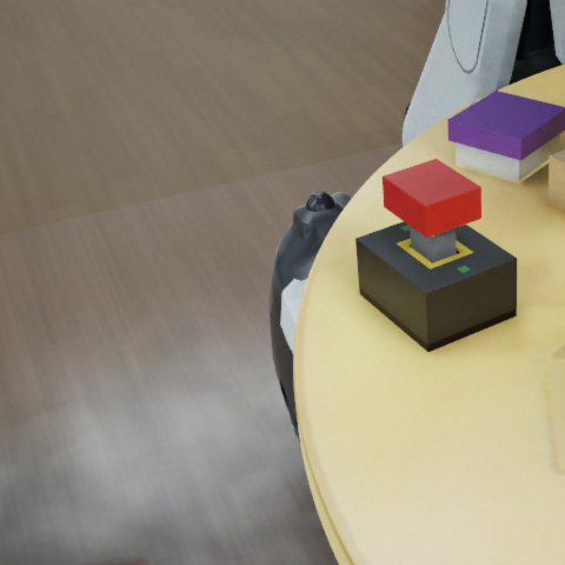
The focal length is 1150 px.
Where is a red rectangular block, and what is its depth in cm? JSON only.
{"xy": [450, 201], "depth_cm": 66.7}
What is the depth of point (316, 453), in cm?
61.6
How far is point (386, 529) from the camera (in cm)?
56.5
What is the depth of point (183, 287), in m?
2.188
